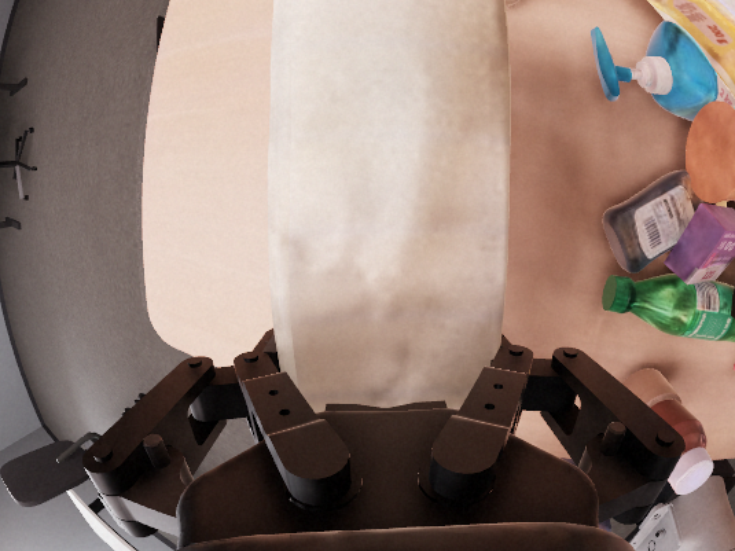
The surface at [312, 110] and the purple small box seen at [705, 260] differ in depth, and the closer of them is the surface at [312, 110].
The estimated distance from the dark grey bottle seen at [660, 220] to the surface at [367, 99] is 0.272 meters.
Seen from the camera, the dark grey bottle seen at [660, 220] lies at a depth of 0.206 meters.
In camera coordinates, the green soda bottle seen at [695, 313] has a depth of 0.196 meters.
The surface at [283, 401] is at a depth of 0.073 meters.
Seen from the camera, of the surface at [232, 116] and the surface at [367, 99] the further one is the surface at [232, 116].
